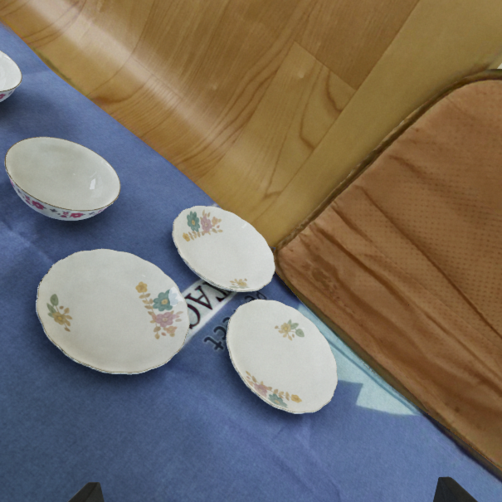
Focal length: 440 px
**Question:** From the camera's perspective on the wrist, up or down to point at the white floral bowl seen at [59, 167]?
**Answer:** up

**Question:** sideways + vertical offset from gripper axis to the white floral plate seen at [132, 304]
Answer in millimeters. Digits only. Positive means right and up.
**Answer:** (-110, -76)

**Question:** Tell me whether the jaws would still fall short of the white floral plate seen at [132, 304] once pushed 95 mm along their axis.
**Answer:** yes

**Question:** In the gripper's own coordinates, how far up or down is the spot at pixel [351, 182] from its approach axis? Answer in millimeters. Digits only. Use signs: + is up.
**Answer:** -23

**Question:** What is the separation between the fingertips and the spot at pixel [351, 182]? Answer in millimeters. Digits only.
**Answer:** 433

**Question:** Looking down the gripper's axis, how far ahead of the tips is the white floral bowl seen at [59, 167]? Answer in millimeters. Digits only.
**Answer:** 325

